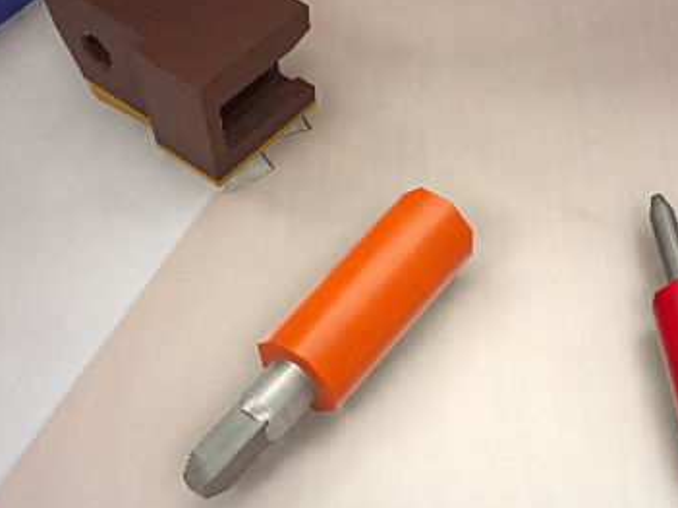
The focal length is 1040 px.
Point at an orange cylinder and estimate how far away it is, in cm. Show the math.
Position in the image: (313, 350)
Opposite edges: (188, 488), (457, 209)
Size in pixels = √((457 − 188)² + (488 − 209)²) = 388 px
Actual size ≈ 7.1 cm
Depth = focal length × actual size ÷ size in pixels = 1040 × 7.1 ÷ 388 = 19.0 cm
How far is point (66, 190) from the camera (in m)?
0.222
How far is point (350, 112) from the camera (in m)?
0.236
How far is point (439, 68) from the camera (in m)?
0.244
